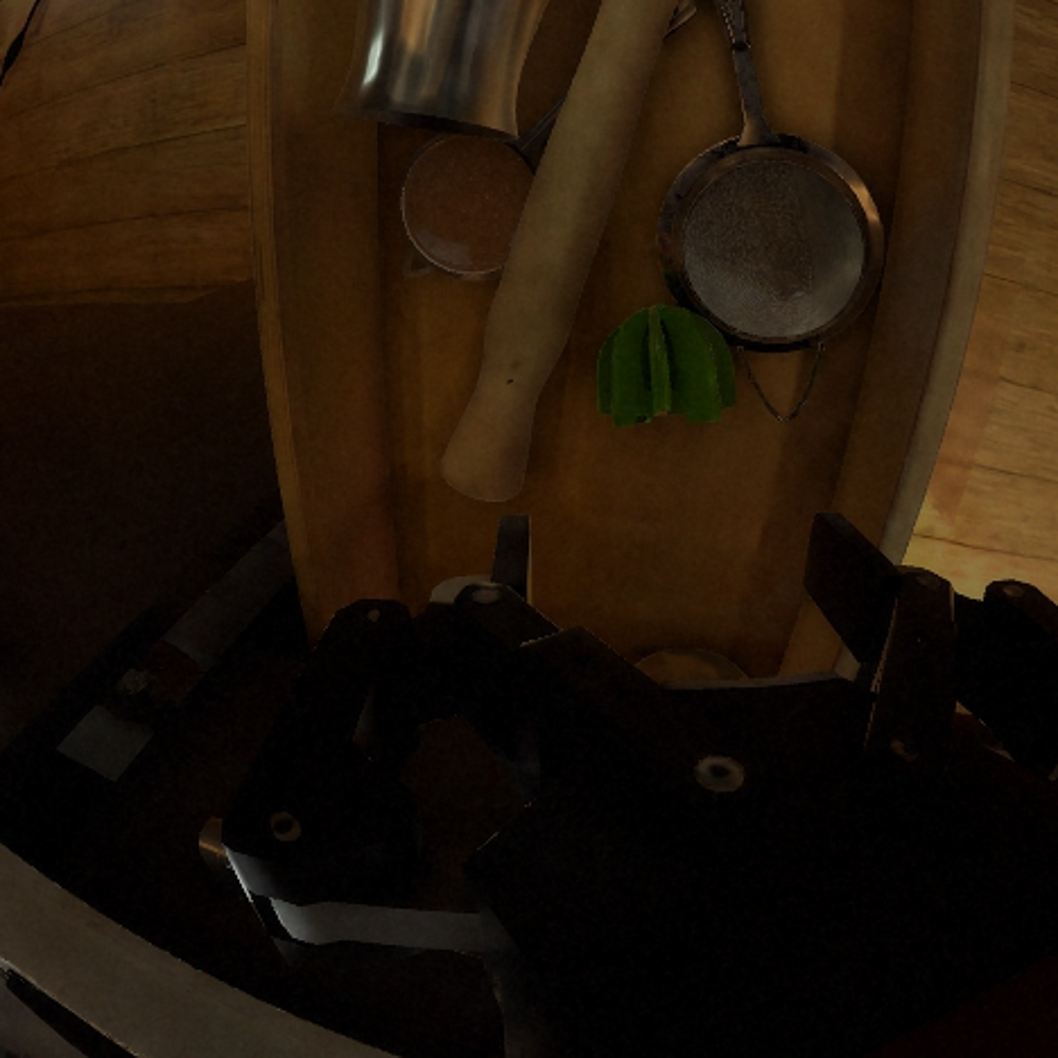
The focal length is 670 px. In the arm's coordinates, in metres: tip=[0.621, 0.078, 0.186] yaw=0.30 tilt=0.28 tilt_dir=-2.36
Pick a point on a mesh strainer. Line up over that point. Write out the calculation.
Mesh strainer: pixel (765, 276)
Where the gripper would land: (689, 392)
Error right in the picture ≈ 0.024 m
Error up in the picture ≈ 0.053 m
Picture right, in the arm's axes = (cos(yaw), sin(yaw)) = (cos(0.30), sin(0.30)) = (0.955, 0.296)
Picture up, in the arm's axes = (-sin(yaw), cos(yaw)) = (-0.296, 0.955)
Move = error right · picture right + error up · picture up = 0.024 · (0.955, 0.296) + 0.053 · (-0.296, 0.955) = (0.007, 0.058) m
New position = tip + move = (0.621, 0.078) + (0.007, 0.058) = (0.628, 0.136) m
Length of the move = √(0.007² + 0.058²) = 0.058 m
Lined up already (within 0.02 m)? 0.058 ≥ 0.02, so no
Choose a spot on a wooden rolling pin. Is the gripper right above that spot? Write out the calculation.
Wooden rolling pin: pixel (503, 444)
Where the gripper would land: (689, 392)
Error right in the picture ≈ -0.083 m
Error up in the picture ≈ -0.036 m
Picture right, in the arm's axes = (cos(yaw), sin(yaw)) = (cos(0.30), sin(0.30)) = (0.955, 0.296)
Picture up, in the arm's axes = (-sin(yaw), cos(yaw)) = (-0.296, 0.955)
Move = error right · picture right + error up · picture up = -0.083 · (0.955, 0.296) + (-0.036) · (-0.296, 0.955) = (-0.069, -0.059) m
New position = tip + move = (0.621, 0.078) + (-0.069, -0.059) = (0.552, 0.019) m
Length of the move = √((-0.069)² + (-0.059)²) = 0.091 m
Lined up (within 0.02 m)? 0.091 ≥ 0.02, so no
